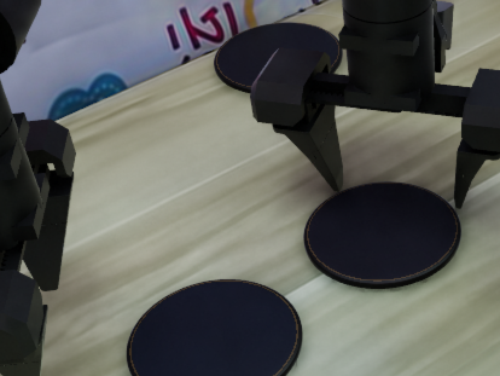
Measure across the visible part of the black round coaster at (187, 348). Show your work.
Physical size ≈ 11.2 cm
Edges: (130, 373), (299, 316)
Size in the image = √((299 − 130)² + (373 − 316)²) = 178 px
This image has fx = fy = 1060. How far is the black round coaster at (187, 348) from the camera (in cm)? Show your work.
Distance = focal length × physical size ÷ size in the image = 1060 × 11.2 ÷ 178 = 66.7 cm
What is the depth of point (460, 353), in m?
0.662
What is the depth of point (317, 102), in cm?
71.4
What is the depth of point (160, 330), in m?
0.684
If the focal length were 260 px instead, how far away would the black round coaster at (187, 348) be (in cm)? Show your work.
Distance = focal length × physical size ÷ size in the image = 260 × 11.2 ÷ 178 = 16.4 cm
